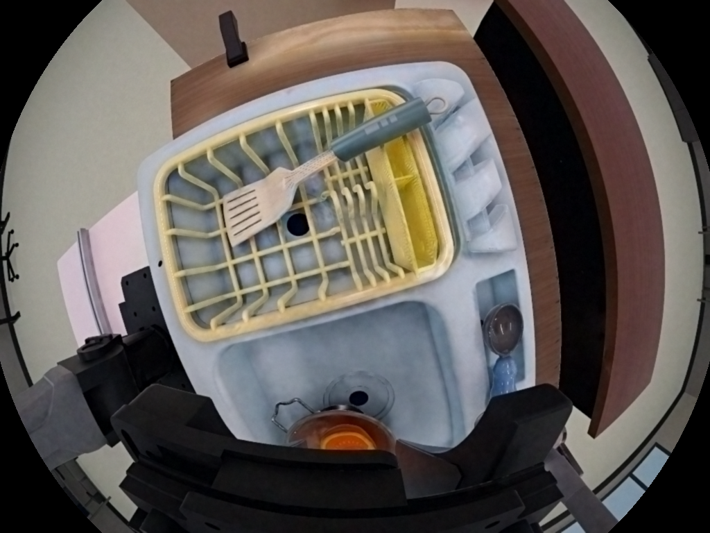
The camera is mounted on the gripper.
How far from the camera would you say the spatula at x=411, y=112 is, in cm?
11.3
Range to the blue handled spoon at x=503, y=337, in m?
0.161
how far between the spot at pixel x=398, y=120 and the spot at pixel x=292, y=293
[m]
0.130
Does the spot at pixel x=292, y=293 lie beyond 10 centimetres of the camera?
yes
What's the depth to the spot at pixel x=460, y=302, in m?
0.151
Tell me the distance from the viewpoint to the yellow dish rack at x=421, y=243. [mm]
158
